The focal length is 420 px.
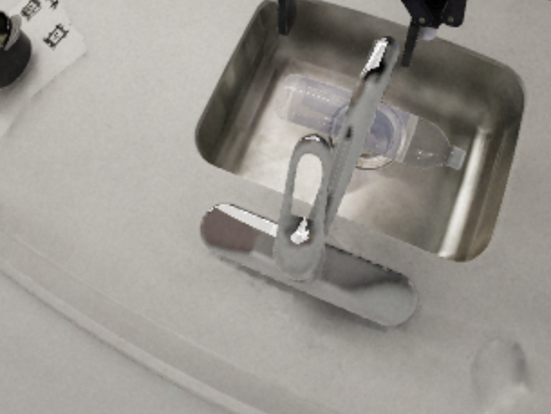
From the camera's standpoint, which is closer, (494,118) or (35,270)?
(35,270)

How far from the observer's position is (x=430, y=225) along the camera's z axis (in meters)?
0.59

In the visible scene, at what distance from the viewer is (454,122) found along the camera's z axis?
617 millimetres

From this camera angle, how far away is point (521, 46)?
474 mm

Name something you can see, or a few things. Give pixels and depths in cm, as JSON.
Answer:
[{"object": "chrome tap spout", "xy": [371, 80], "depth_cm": 34.0}, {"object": "clear water bottle", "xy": [418, 141], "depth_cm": 54.9}, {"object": "tap base plate", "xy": [241, 226], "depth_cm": 46.2}, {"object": "chrome tap handle", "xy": [300, 254], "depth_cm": 35.8}, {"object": "white paper sheet", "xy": [51, 29], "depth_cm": 57.6}, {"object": "black pot", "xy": [6, 58], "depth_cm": 51.2}]

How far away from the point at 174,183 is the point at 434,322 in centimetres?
34.1

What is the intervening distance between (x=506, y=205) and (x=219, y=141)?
0.41m

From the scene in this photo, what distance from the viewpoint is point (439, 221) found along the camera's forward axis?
0.59 meters

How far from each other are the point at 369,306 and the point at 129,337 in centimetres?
24.6

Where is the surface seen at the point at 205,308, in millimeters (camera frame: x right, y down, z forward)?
(-79, 115, 465)

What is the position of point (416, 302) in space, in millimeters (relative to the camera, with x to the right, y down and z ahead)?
(154, 105, 437)

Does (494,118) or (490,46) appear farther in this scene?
(494,118)

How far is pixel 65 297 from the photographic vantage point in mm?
400

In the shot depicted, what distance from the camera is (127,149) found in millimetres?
515

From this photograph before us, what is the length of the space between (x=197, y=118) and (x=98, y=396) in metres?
0.35

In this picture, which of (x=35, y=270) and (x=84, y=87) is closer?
(x=35, y=270)

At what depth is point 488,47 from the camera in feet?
1.57

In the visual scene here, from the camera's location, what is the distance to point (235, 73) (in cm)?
57.5
